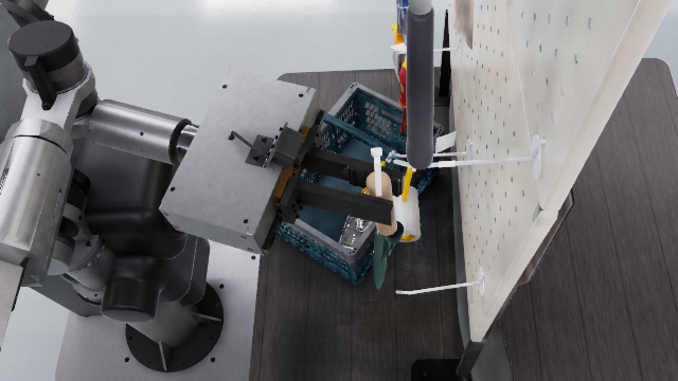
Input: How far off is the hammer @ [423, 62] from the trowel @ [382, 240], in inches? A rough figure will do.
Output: 11 inches
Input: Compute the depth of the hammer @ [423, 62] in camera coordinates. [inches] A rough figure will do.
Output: 13 inches
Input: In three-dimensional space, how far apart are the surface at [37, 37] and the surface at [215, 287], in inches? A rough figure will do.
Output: 44 inches
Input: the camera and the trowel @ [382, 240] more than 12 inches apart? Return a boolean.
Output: true
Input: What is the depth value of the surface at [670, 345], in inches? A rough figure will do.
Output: 40 inches
